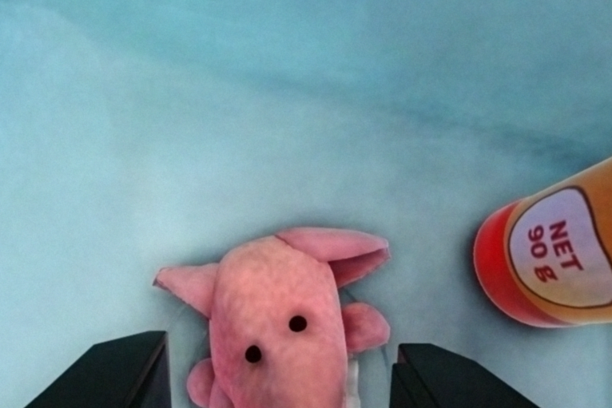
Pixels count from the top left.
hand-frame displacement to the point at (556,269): 5.8 cm right, then 1.7 cm up, then 1.9 cm forward
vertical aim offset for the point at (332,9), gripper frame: 7.4 cm up
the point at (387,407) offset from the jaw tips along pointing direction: 3.1 cm
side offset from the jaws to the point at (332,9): 1.5 cm right
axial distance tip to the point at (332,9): 5.0 cm
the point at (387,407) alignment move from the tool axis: 2.9 cm right, then 2.4 cm down
